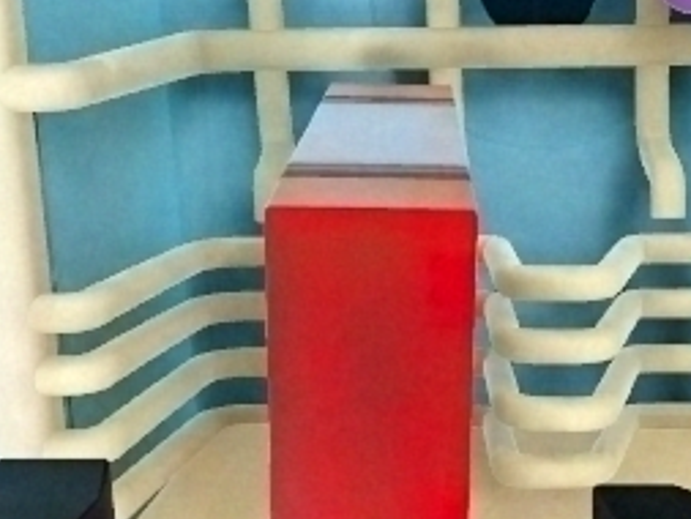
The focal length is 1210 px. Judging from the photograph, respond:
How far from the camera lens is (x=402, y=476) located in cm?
9.6

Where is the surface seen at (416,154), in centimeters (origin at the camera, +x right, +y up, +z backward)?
(0.7, 1.0, -11.1)

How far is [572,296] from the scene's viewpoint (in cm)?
13.4

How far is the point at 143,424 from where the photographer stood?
0.455 feet

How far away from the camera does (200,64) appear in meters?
0.166

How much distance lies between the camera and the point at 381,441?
9.6 centimetres

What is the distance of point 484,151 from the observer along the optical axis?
0.179 meters

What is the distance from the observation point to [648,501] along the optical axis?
0.075m

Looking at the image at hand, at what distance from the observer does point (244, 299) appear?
6.66 inches

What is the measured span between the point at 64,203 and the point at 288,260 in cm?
5.5

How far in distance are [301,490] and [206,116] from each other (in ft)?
0.306

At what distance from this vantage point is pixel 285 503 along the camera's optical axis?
9.8 cm

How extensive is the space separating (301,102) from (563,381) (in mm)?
59

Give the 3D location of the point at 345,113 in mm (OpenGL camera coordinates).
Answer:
(0, 16, -135)

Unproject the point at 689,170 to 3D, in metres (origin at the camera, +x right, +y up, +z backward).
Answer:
(0.051, 0.013, -0.177)
